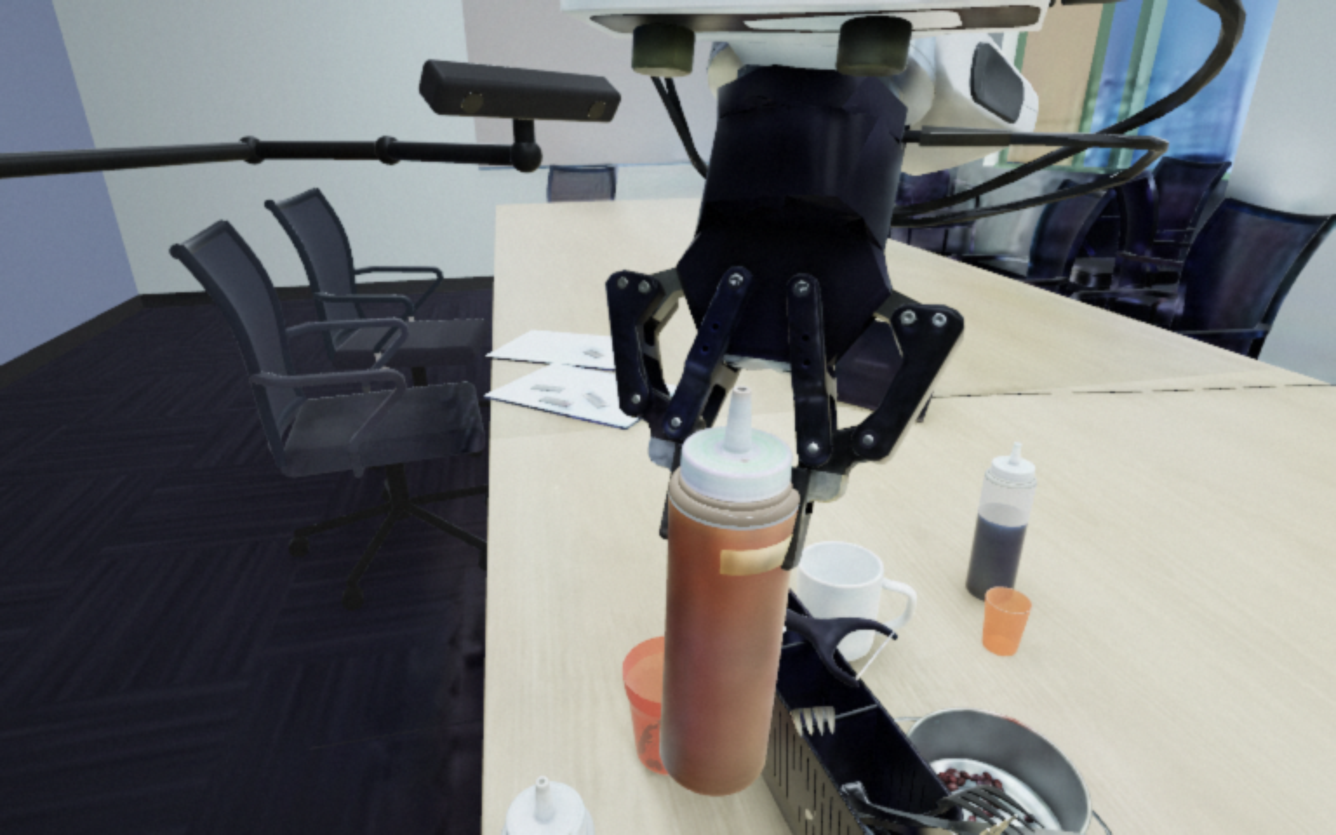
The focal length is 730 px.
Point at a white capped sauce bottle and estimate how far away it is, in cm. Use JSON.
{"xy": [1004, 496], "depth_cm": 70.9}
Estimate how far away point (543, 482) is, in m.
1.01
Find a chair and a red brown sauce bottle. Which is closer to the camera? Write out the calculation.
Chair: at (413, 413), depth ~ 206.4 cm
Red brown sauce bottle: at (708, 642), depth ~ 26.8 cm
Depths: 26.8 < 206.4
Closer to the camera: red brown sauce bottle
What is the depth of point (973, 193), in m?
0.33
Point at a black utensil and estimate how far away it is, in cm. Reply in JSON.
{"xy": [823, 630], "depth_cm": 53.3}
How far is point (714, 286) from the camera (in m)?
0.28
